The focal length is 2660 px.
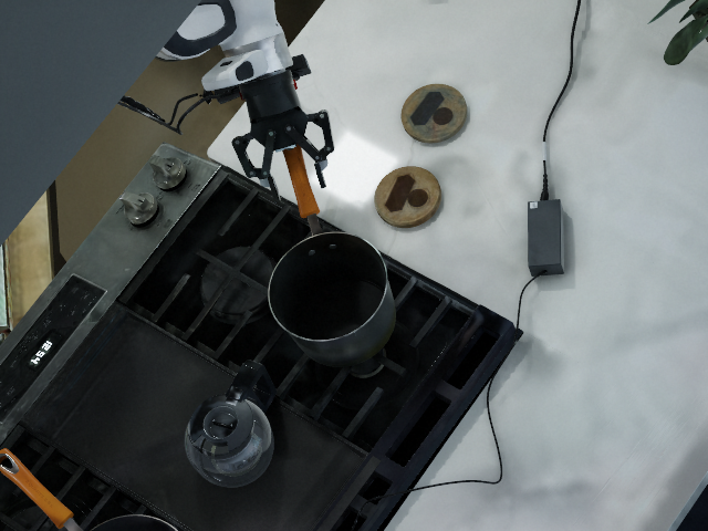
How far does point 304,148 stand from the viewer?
3.712 m

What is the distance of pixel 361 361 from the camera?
3.734 metres

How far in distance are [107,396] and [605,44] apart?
2.955ft

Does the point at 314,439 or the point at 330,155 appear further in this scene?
the point at 330,155

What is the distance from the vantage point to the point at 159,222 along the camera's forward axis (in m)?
3.963

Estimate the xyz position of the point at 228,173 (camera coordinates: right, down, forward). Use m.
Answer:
(-0.187, -0.138, 3.959)

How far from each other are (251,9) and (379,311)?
452 mm

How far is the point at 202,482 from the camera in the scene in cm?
371.8

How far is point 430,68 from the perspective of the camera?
3.991 meters

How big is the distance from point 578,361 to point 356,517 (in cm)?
38.4

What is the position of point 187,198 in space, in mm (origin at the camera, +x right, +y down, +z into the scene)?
(-249, -100, 3968)

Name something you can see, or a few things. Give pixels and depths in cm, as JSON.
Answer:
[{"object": "coaster", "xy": [397, 191], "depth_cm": 389.0}, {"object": "dark pot", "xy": [322, 304], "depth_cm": 380.2}, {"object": "black stove grate", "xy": [188, 339], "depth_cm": 383.2}, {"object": "black power adapter", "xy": [540, 217], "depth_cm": 379.4}, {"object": "glass coffee pot", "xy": [236, 424], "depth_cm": 365.1}]

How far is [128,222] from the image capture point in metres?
3.991

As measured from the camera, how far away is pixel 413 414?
3690mm

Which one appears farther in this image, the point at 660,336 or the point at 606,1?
the point at 606,1

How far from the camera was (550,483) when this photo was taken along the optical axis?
3.633m

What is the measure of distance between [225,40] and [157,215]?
0.406 m
